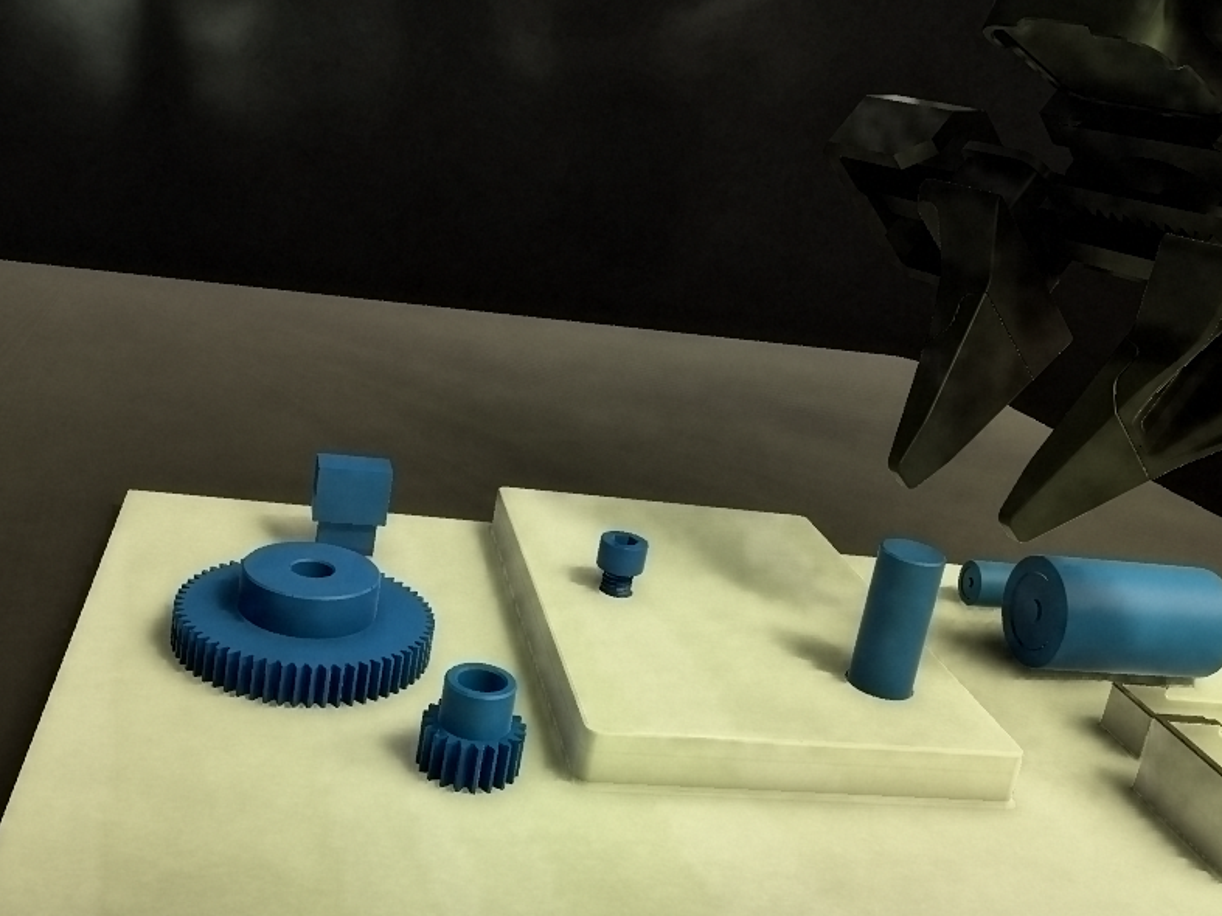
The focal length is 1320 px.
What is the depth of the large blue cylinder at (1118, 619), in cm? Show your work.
Real size: about 3.3 cm
Opposite edges: (1115, 673), (1123, 562)
Size in pixels = sqrt((1123 - 1115)^2 + (673 - 562)^2) = 111 px
Depth = focal length * real size / size in pixels = 1320 * 3.3 / 111 = 39.2 cm
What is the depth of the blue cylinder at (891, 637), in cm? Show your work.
Real size: about 3.9 cm
Opposite edges: (877, 696), (915, 542)
Size in pixels = sqrt((915 - 877)^2 + (696 - 542)^2) = 159 px
Depth = focal length * real size / size in pixels = 1320 * 3.9 / 159 = 32.4 cm
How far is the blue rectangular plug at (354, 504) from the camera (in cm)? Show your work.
Real size: about 2.2 cm
Opposite edges: (312, 499), (388, 508)
Size in pixels = sqrt((388 - 312)^2 + (508 - 499)^2) = 77 px
Depth = focal length * real size / size in pixels = 1320 * 2.2 / 77 = 37.7 cm
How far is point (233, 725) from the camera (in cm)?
28.4
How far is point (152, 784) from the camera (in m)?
0.26
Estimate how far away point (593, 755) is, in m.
0.28
